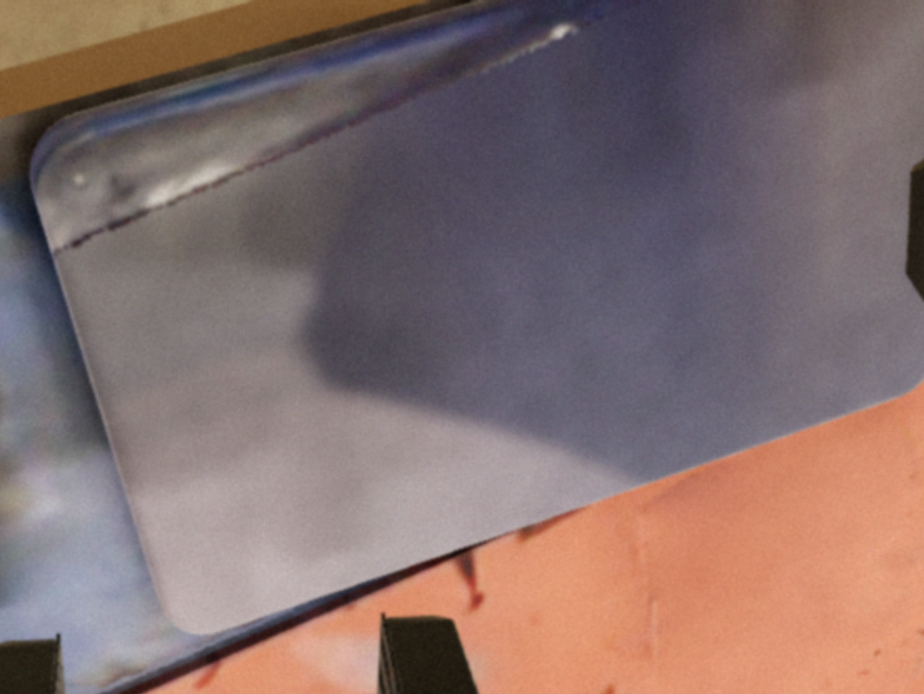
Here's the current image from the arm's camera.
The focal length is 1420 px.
**Question:** In the camera on the hand, the point at [527, 414] is how much up or down from the gripper center line?
**Answer:** Should be 1.9 centimeters up.

**Question:** how far forward along the approach axis is the point at [187, 507] relative to the finger tips
**Answer:** About 1.5 centimeters, forward only.

**Question:** How long is a straight line from the fingertips to the point at [229, 608]?
**Answer:** It measures 1.7 centimeters.

**Question:** Lateral offset direction of the point at [527, 414] relative to the TCP: left or right?
**Answer:** Right for the point at [527, 414].

**Question:** Along the approach axis only, how far from the fingertips to the point at [527, 414]?
**Answer:** Estimated 2.7 centimeters.

**Question:** State the up/down offset of the point at [187, 507] from the gripper's pointing line in the gripper frame.
**Answer:** Approximately 1.4 centimeters up.

**Question:** teleop check: sideways distance from claw to the point at [187, 507]?
**Answer:** 0.3 centimeters to the left, approximately.

